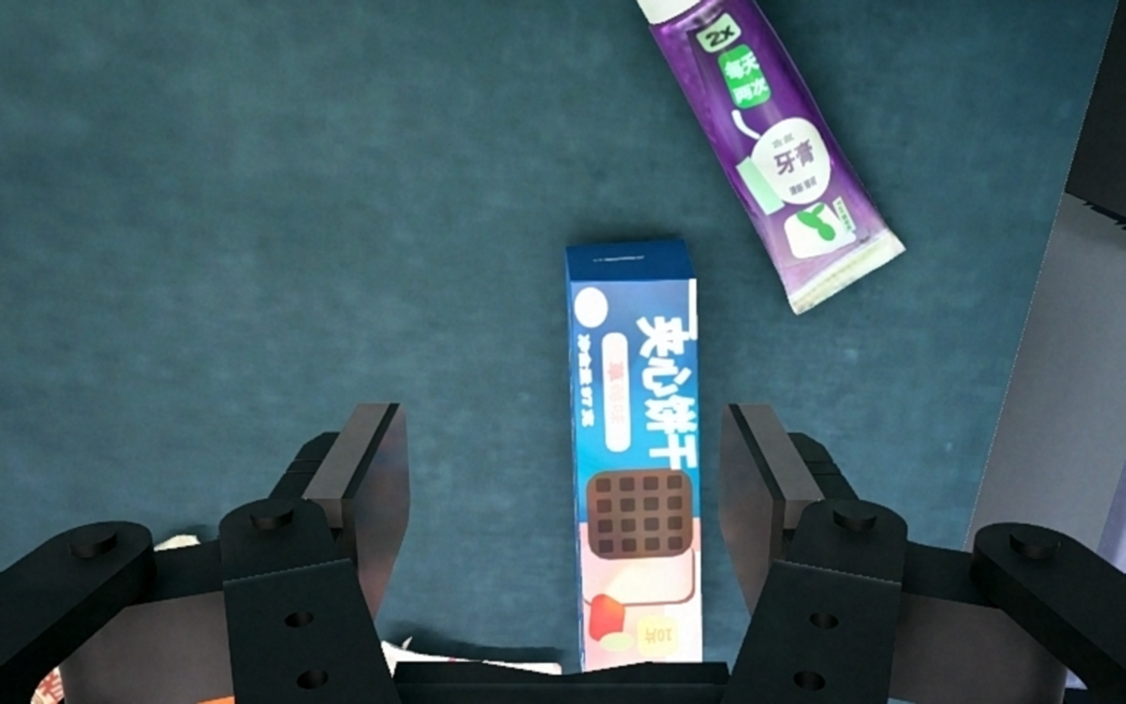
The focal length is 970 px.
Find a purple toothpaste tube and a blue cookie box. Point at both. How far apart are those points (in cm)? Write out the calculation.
Purple toothpaste tube: at (758, 110), depth ≈ 35.7 cm
Blue cookie box: at (659, 431), depth ≈ 38.6 cm
Gap in the image plane ≈ 12.6 cm
Depth gap = 38.6 - 35.7 = 2.9 cm
Straight-line distance = √(gap in the image plane² + depth gap²) = √(12.6² + 2.9²) = 12.9 cm
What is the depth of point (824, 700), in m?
0.075
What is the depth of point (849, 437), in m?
0.444
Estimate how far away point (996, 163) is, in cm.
39.8
